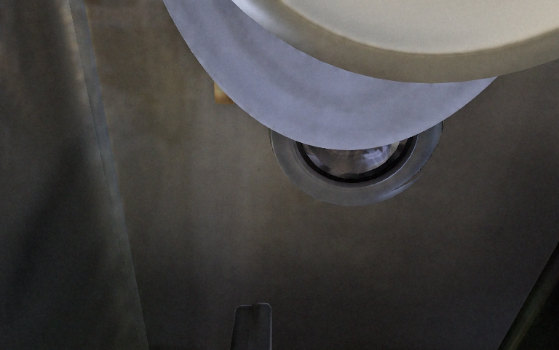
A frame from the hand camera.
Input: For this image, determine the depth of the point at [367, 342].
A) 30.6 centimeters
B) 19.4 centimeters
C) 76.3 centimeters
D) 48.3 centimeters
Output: A
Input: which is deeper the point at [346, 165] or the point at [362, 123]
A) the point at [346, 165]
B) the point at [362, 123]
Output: A
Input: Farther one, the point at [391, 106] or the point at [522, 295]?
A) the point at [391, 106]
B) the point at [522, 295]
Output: B
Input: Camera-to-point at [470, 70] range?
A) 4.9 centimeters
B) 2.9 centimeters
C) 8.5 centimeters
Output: C
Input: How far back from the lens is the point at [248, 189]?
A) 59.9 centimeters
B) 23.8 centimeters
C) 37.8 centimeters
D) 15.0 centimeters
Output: B
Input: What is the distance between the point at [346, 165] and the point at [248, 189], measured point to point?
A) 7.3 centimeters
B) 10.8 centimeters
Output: A
